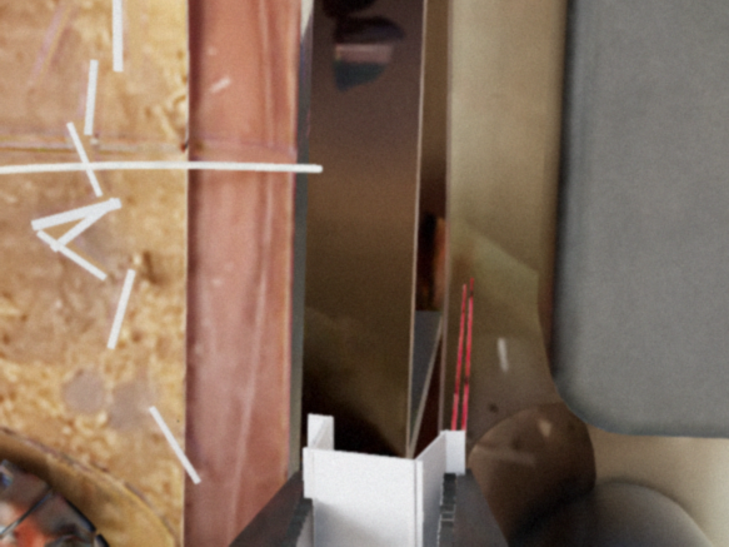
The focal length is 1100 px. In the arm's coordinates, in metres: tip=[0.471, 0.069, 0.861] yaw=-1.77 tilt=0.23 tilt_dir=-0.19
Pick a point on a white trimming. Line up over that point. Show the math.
White trimming: at (114, 204)
Going straight down, the gripper lands at: (473, 86)
Offset right in the picture: about -0.077 m
Offset up in the picture: about 0.001 m
Picture right, in the arm's axes = (cos(yaw), sin(yaw)) = (cos(-1.77), sin(-1.77)) = (-0.198, -0.980)
Picture up, in the arm's axes = (-sin(yaw), cos(yaw)) = (0.980, -0.198)
Move = offset right * picture right + offset up * picture up = -0.077 * (-0.198, -0.980) + 0.001 * (0.980, -0.198) = (0.016, 0.075) m
Goal = tip + move = (0.471, 0.069) + (0.016, 0.075) = (0.487, 0.144) m
Length of the move = sqrt(0.016^2 + 0.075^2) = 0.077 m
Lined up before the move (within 0.02 m)? 0.077 >= 0.02, so no
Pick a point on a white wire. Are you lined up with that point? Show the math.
White wire: at (204, 165)
Going straight down, the gripper lands at: (473, 86)
Offset right in the picture: about -0.056 m
Offset up in the picture: about 0.010 m (as if seen from straight overhead; perspective puts the point's pixel below the landing spot)
Picture right, in the arm's axes = (cos(yaw), sin(yaw)) = (cos(-1.77), sin(-1.77)) = (-0.198, -0.980)
Picture up, in the arm's axes = (-sin(yaw), cos(yaw)) = (0.980, -0.198)
Move = offset right * picture right + offset up * picture up = -0.056 * (-0.198, -0.980) + 0.010 * (0.980, -0.198) = (0.021, 0.053) m
Goal = tip + move = (0.471, 0.069) + (0.021, 0.053) = (0.492, 0.122) m
Length of the move = sqrt(0.021^2 + 0.053^2) = 0.057 m
Lined up (within 0.02 m)? 0.057 >= 0.02, so no
